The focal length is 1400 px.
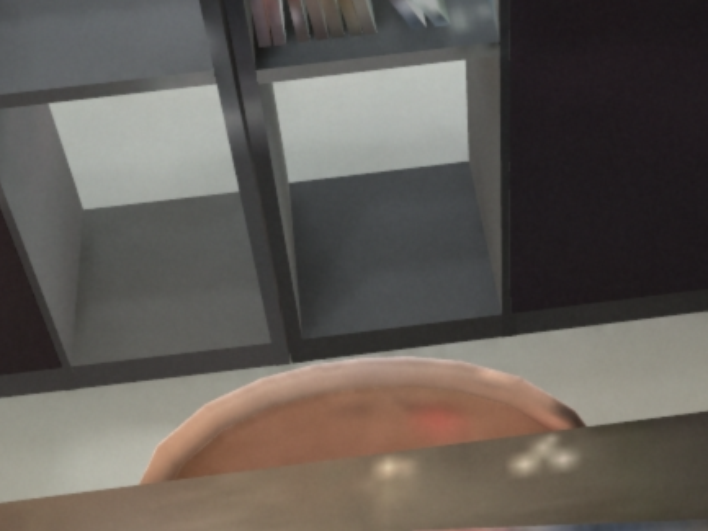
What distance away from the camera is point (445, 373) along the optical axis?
53.10 inches

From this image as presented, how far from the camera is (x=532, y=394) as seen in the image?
1339 mm

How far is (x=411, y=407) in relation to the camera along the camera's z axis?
1.384 meters

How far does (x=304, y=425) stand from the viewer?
4.568ft

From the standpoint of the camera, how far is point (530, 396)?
1.338m

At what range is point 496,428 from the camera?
1378mm

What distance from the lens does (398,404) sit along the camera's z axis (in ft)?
4.539

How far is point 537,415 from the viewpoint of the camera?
4.393 ft

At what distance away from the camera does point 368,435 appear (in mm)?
1411
